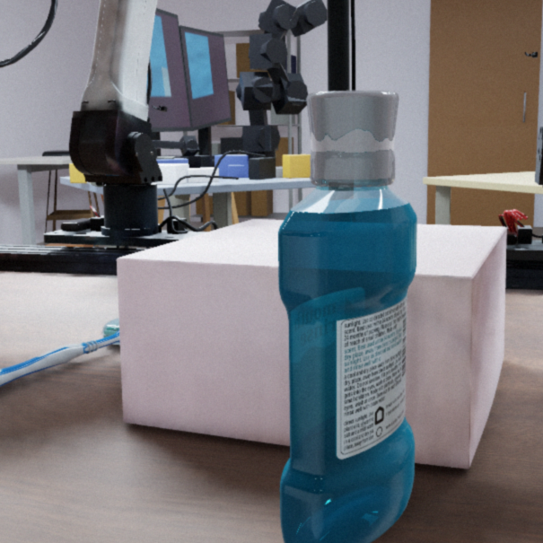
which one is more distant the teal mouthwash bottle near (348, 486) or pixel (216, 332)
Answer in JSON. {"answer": "pixel (216, 332)"}
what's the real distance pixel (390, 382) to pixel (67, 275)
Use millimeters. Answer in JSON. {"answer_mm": 638}
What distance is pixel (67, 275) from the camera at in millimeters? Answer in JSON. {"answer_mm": 871}
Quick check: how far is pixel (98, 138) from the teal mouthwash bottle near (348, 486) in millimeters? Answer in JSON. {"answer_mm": 633}
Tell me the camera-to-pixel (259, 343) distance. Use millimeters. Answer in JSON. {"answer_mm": 386}
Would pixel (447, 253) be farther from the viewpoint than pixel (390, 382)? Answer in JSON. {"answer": true}
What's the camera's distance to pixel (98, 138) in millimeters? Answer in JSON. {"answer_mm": 831}
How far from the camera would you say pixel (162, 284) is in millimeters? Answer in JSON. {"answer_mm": 402}
